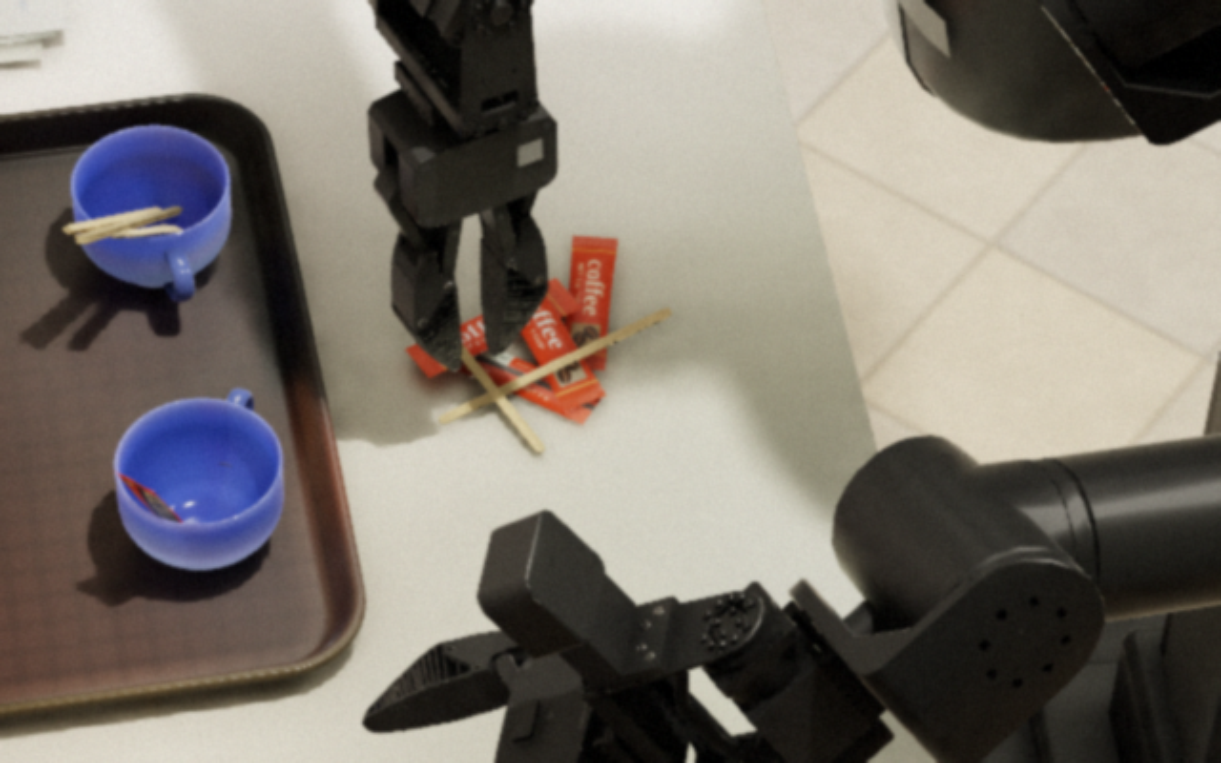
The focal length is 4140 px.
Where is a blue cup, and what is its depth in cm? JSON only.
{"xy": [191, 456], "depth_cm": 215.8}
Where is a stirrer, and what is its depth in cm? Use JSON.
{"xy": [517, 422], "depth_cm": 220.4}
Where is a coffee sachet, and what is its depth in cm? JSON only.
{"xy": [537, 390], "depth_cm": 222.3}
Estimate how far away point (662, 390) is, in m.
2.232
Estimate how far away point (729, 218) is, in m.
2.318
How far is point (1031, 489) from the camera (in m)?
1.771
